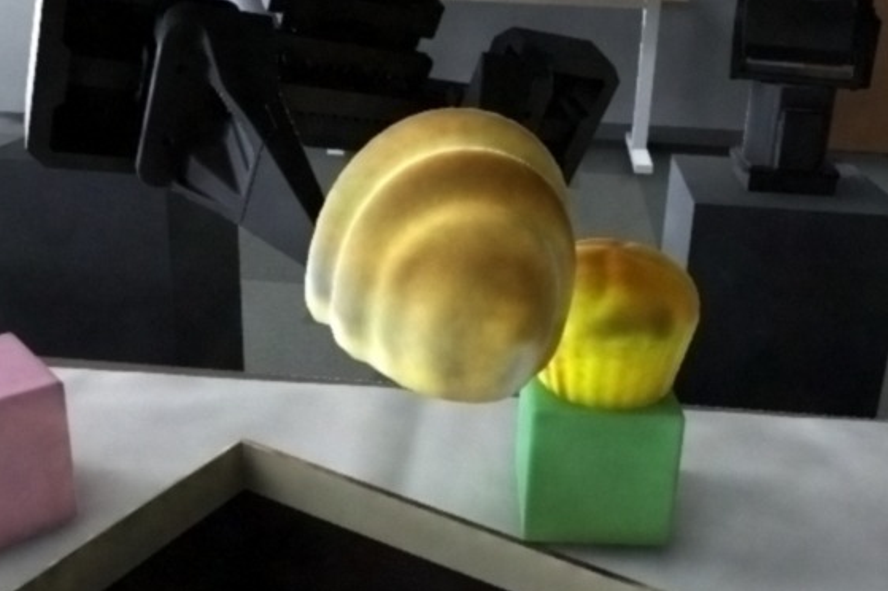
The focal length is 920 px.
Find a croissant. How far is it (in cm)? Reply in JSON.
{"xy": [453, 294], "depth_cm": 18.8}
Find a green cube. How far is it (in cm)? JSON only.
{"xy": [607, 474], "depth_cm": 36.1}
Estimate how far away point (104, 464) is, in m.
0.414
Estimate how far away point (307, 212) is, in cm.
22.9
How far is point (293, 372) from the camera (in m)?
2.128
